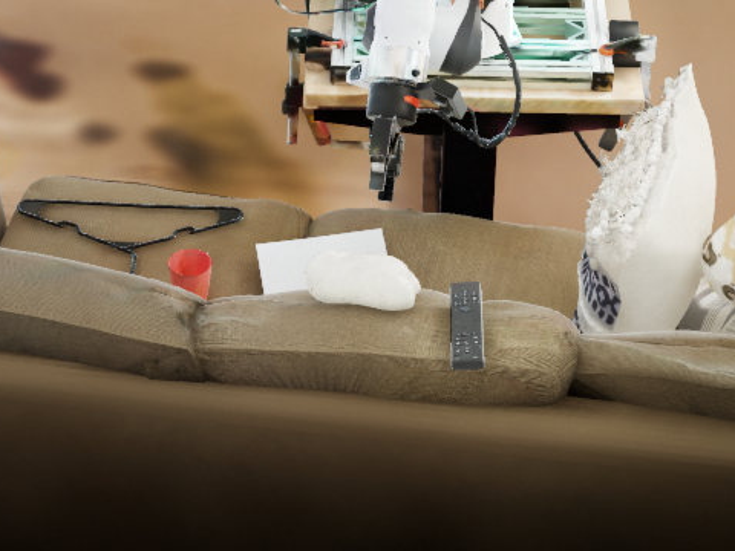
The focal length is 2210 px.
Q1. Between the black clothes hanger seen at (231, 211) and the black remote seen at (470, 328), which is further from where the shot was taken?
[1] the black clothes hanger
[2] the black remote
A1. 1

Q2. How much distance separates the camera from the fringed pillow seen at (640, 219)?
[1] 16.5 ft
[2] 11.1 ft
A2. 2

Q3. how far away is the spot at pixel (689, 149) from the fringed pillow seen at (640, 219)
[1] 0.3 ft
[2] 1.7 ft
[3] 0.8 ft
[4] 0.2 ft
A3. 3

Q4. What's the depth of the spot at pixel (449, 46) in this frame?
[1] 1.2 ft
[2] 5.2 ft
[3] 10.9 ft
[4] 2.5 ft
A4. 3

Q5. The spot at pixel (513, 143) closer than 8 ft to the lens?
[1] No
[2] Yes
A5. 1

